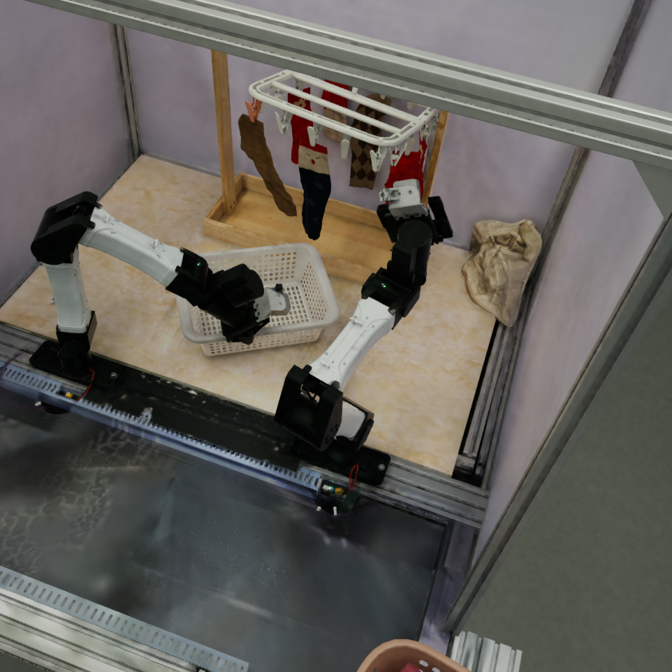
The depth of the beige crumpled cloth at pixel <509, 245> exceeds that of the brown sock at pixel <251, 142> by 0.8 feet.
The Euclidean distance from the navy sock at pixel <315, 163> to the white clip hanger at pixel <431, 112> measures 0.9 feet.
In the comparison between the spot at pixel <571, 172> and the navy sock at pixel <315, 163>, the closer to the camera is the navy sock at pixel <315, 163>.
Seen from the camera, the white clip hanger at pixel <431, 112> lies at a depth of 5.1 feet.
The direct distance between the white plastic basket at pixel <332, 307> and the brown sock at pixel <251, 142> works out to 1.3 feet.
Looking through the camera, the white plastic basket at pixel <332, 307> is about 5.4 feet away.
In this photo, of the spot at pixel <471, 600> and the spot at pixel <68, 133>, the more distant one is the spot at pixel <68, 133>.
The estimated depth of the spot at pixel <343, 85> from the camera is 5.8 feet.
